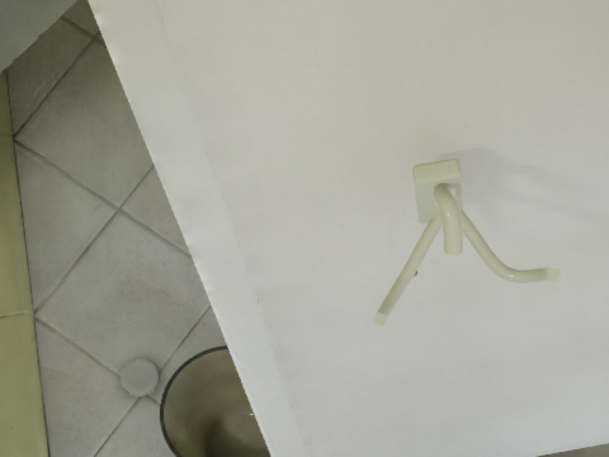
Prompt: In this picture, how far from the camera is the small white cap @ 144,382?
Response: 1.641 metres.

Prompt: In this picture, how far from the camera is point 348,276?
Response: 0.912 metres.

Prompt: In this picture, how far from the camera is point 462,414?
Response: 1.139 metres.

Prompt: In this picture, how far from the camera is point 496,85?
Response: 0.756 metres.

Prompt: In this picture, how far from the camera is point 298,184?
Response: 0.809 metres.

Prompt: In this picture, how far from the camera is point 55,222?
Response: 1.697 metres.

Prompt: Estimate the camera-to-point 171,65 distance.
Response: 0.697 metres.

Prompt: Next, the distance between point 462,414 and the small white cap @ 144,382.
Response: 0.543 metres.

